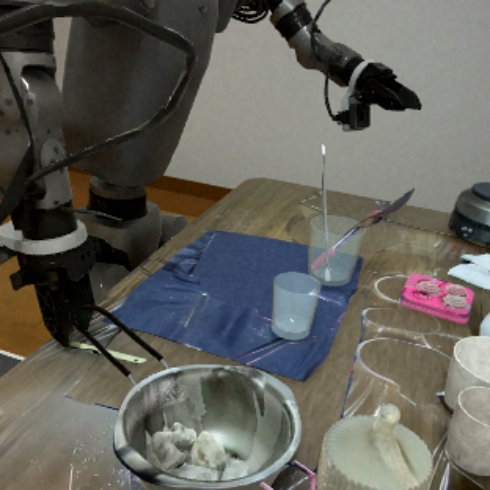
What's the end-to-end length of the clear cup at [299, 318] (m)?
Answer: 0.075 m
What does the clear cup at [299, 318] measure across (m)?
Answer: 0.046 m
Checking: how far is the off-white chunk at [179, 437] from my camera right now (m)?
Answer: 0.456 m
